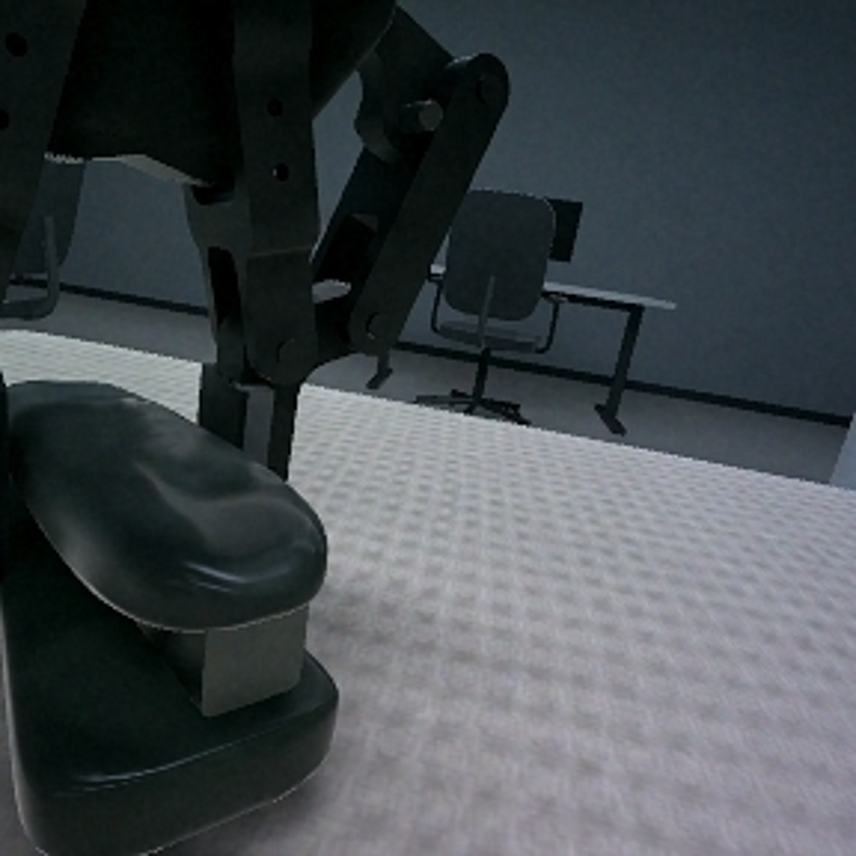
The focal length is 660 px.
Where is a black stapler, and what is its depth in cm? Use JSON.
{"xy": [167, 521], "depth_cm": 7.8}
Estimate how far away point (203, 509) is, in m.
0.082
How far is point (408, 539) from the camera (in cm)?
17.4
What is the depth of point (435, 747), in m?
0.102
